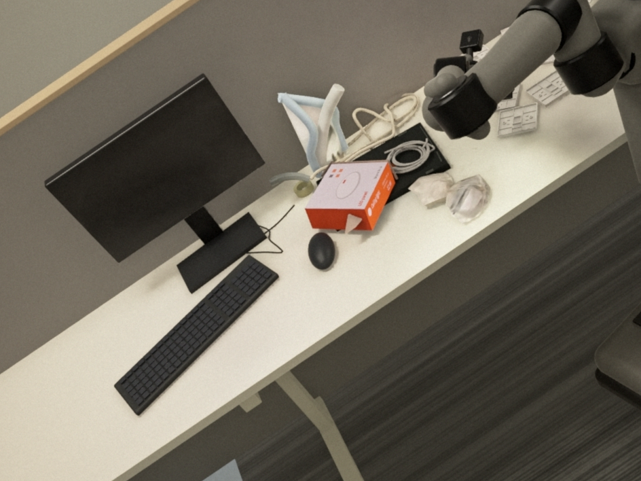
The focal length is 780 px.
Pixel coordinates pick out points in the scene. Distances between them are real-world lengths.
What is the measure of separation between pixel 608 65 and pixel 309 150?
2.737 ft

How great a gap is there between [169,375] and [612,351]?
3.588 feet

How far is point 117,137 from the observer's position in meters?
1.747

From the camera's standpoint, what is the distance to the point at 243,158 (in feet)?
6.175

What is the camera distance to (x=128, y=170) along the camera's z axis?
1.796 metres

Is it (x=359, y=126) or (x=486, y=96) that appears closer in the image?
(x=486, y=96)

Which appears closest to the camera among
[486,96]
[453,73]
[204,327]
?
[486,96]

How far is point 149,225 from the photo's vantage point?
1.887 metres

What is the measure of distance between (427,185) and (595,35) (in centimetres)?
57.0

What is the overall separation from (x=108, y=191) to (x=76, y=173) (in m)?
0.084

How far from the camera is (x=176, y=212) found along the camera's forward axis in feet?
6.222

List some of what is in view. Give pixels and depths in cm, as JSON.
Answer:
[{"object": "white faceplate", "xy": [510, 117], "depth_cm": 179.3}, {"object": "black monitor", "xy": [131, 205], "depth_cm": 184.4}, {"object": "black keyboard", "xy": [174, 349], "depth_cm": 176.5}, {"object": "cream cord", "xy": [373, 143], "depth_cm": 193.7}]

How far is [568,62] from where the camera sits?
4.108 ft

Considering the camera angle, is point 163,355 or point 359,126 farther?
point 359,126

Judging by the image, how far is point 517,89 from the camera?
6.083 feet

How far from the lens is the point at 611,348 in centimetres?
195.8

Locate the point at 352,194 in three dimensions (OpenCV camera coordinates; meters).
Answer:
(0.073, -0.104, 1.767)

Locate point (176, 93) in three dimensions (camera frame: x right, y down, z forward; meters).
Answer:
(-0.323, -0.331, 1.754)
